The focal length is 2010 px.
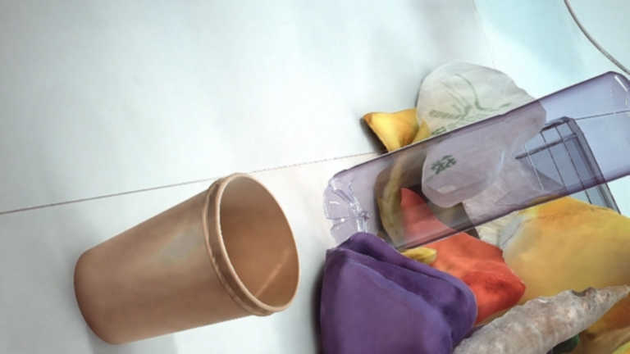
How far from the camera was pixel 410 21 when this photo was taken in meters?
1.479

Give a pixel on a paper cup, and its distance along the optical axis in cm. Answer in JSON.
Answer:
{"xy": [239, 220], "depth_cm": 103.7}

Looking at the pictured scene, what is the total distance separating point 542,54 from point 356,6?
1.038ft

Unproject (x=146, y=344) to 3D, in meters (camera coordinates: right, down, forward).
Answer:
(-0.089, 0.089, 1.064)

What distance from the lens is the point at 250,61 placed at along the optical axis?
1.256 m

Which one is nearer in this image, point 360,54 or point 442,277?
point 442,277

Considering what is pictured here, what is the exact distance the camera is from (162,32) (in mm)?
1179

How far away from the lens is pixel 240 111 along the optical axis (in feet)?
4.024

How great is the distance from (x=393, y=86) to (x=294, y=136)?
16.5 centimetres

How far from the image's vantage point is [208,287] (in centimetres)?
98.2

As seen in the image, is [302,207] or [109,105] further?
[302,207]

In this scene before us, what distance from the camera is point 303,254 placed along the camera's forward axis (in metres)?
1.236

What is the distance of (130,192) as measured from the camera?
3.603 feet

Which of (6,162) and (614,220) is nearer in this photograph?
(6,162)

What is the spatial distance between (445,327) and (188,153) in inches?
7.12

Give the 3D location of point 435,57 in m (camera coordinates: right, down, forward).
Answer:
(0.090, -0.089, 1.497)

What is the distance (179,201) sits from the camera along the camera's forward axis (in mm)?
1136

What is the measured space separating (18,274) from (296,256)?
14.2cm
